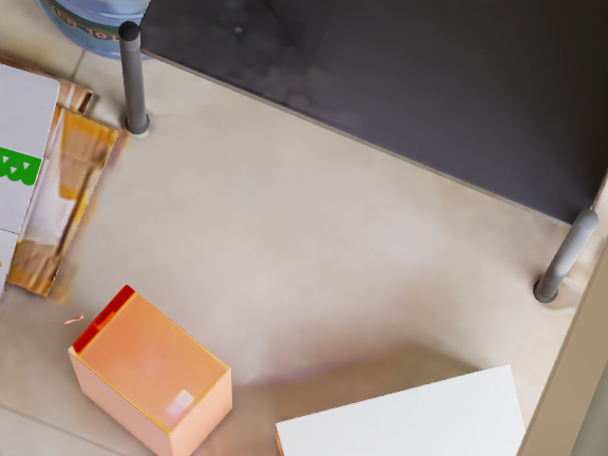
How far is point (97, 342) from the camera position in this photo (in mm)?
3882

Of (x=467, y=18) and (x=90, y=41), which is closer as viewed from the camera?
(x=467, y=18)

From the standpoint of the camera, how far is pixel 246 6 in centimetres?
384.3

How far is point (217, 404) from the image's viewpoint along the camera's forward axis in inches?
158.44

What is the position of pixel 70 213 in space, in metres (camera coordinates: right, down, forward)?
(-0.304, -0.018, 4.204)

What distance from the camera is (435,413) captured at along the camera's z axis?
4051 millimetres

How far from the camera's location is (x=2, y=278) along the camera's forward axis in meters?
4.152

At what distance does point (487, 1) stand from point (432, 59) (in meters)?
0.097

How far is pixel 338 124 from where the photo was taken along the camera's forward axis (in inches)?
150.13

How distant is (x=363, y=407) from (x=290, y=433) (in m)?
0.097

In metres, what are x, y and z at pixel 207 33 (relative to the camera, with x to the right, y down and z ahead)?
(-0.114, -0.231, 3.835)

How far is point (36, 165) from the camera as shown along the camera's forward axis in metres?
4.178

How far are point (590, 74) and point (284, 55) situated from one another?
0.363 meters

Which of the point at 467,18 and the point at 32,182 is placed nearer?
the point at 467,18

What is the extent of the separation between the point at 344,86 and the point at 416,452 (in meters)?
0.506

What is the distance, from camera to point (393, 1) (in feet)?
12.619

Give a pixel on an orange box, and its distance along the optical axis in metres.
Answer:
(146, 386), 3.876 metres
